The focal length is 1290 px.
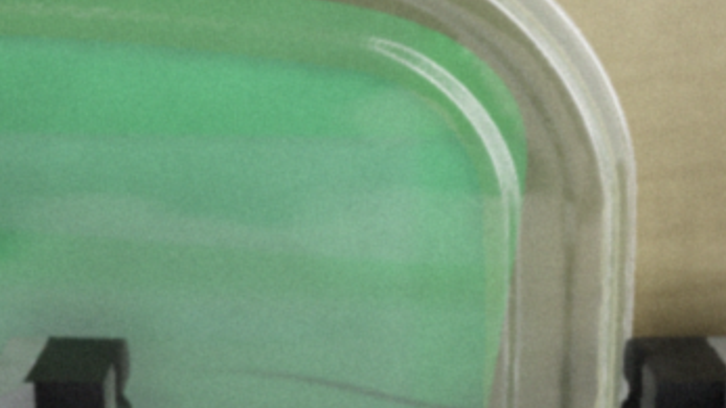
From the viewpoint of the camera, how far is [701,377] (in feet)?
0.503

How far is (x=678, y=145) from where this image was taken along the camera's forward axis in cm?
16.4

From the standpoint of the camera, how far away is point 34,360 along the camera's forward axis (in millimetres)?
157

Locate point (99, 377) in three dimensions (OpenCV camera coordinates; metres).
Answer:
(-0.031, 0.020, 0.152)

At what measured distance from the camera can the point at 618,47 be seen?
16.1 cm

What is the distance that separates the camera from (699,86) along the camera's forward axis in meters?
0.161

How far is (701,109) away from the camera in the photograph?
0.162 meters

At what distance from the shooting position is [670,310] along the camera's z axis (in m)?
0.170

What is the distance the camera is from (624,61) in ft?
0.530

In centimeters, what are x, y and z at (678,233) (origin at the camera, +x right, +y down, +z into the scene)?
(4.1, 0.4, 16.7)

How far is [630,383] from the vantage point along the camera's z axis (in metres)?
0.166
